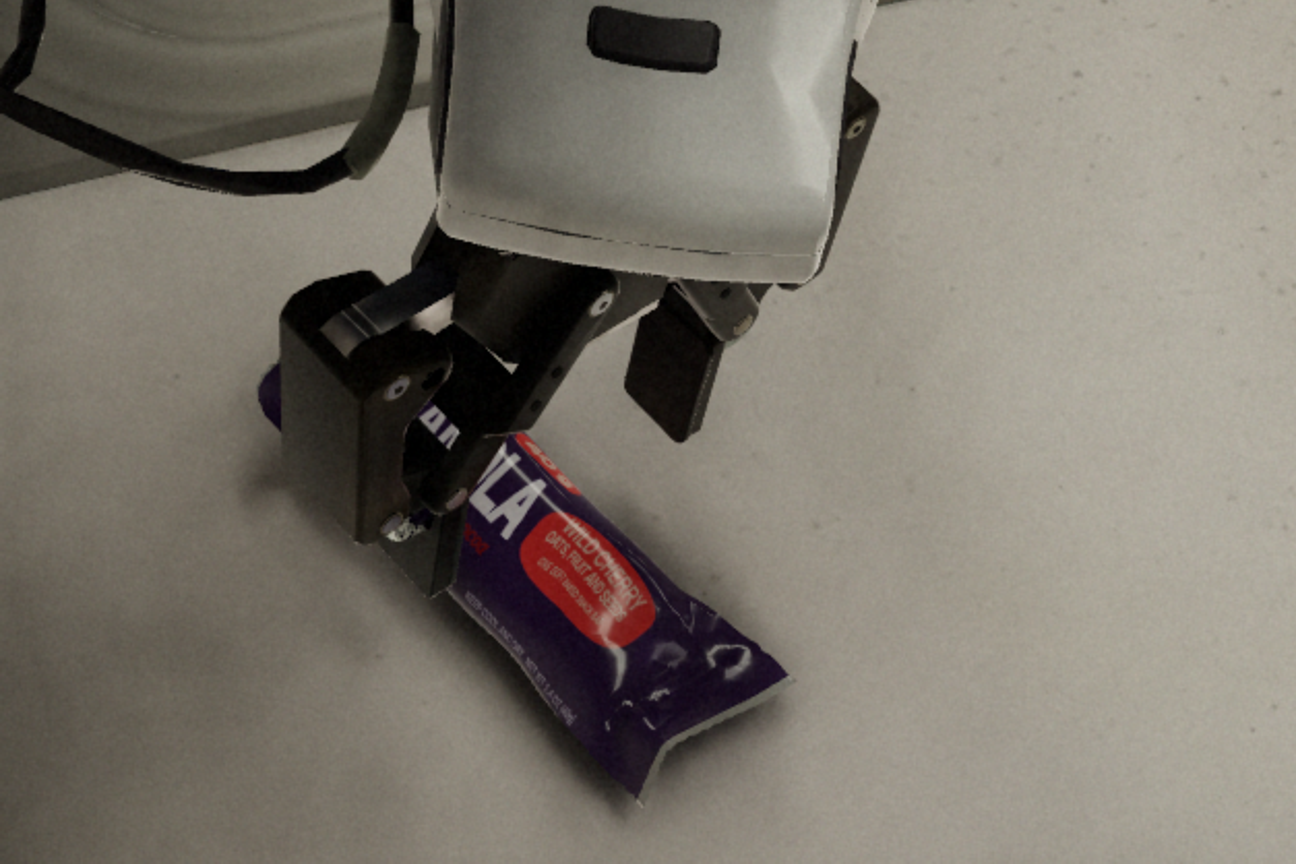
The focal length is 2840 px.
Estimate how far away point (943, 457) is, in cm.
70.3
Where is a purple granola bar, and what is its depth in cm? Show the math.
Pixel: (571, 627)
Endpoints: (533, 684), (651, 560)
Span in the image = √((651 - 533)² + (684 - 560)²) = 171 px
Actual span ≈ 4.0 cm
Distance = focal length × actual span / span in the image = 2840 × 4.0 / 171 = 66.4 cm
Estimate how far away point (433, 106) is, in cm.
54.9
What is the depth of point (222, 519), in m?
0.684
